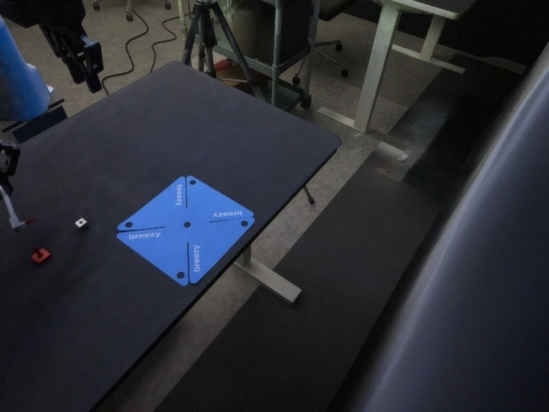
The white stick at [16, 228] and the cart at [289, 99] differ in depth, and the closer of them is the white stick.
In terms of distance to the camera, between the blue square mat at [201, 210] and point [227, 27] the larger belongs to point [227, 27].
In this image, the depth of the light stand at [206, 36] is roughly 125.6 cm.
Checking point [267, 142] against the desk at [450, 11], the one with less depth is point [267, 142].
